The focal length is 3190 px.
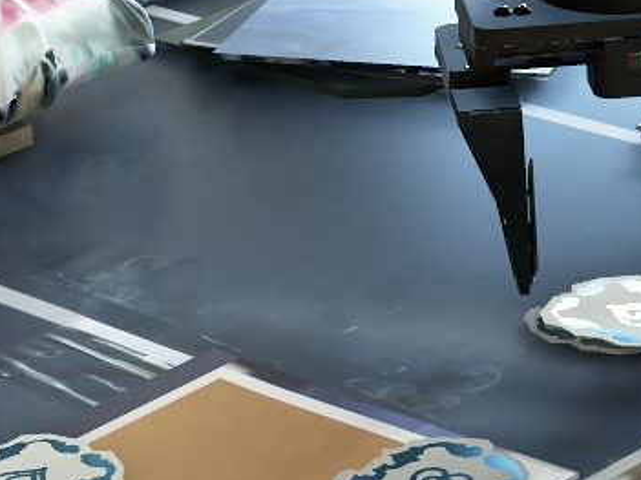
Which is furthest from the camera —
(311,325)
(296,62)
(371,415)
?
(296,62)

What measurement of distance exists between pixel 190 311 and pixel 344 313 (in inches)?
2.09

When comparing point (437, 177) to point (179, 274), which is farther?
point (437, 177)

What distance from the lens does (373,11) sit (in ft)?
4.376

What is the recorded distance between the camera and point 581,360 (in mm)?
1039

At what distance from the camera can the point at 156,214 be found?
1.175 metres

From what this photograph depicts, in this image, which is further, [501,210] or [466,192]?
[466,192]

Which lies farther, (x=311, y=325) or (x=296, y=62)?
(x=296, y=62)

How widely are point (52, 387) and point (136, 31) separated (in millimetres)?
279

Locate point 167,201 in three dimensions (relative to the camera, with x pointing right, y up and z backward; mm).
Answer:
(-57, 14, -1187)

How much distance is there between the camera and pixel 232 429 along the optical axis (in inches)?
39.32

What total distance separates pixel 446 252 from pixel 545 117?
0.137 metres

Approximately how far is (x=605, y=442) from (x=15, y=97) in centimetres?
32.7

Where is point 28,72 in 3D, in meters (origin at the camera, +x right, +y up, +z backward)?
(-0.111, 0.064, -1.217)

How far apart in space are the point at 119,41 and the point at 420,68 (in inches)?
4.78

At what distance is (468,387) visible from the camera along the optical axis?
3.360ft

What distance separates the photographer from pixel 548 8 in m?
1.002

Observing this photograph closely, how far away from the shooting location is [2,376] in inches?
41.38

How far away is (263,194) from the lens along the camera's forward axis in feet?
3.898

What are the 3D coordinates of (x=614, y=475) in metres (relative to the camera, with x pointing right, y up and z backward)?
(0.089, -0.071, -0.962)

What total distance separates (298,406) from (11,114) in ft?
0.816

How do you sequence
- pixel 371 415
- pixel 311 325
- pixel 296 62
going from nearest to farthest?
pixel 371 415 → pixel 311 325 → pixel 296 62

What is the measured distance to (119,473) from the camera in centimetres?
97.0
